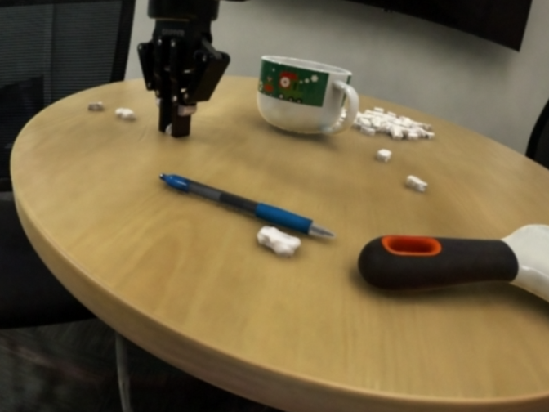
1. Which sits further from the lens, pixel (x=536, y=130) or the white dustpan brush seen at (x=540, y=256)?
Pixel (x=536, y=130)
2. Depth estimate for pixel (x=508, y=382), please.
15.3 cm
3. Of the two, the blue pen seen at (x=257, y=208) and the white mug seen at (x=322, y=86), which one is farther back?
The white mug
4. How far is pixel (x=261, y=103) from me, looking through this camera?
47.0 cm
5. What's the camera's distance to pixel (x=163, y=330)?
16.5 cm
